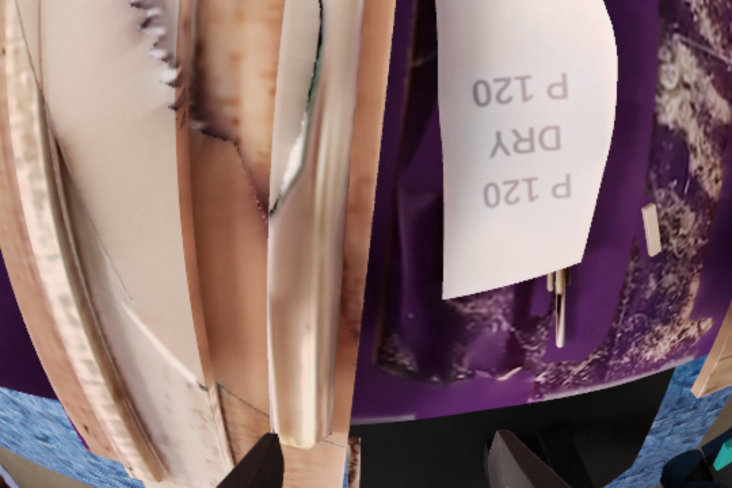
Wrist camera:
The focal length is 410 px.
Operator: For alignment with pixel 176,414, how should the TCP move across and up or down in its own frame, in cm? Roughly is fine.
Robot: 8 cm left; 4 cm down.
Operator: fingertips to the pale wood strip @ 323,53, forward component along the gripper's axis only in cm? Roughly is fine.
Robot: ~4 cm.
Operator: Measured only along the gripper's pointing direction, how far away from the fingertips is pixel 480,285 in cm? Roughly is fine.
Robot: ~6 cm.
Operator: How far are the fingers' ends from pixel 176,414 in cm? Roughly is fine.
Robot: ~10 cm.
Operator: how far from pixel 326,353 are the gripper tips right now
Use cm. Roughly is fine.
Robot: ~4 cm.
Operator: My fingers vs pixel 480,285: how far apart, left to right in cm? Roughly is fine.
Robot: 3 cm right.
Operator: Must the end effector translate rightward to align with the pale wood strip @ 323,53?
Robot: Nope.
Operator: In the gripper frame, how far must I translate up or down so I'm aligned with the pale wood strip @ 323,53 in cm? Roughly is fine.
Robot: 9 cm up.
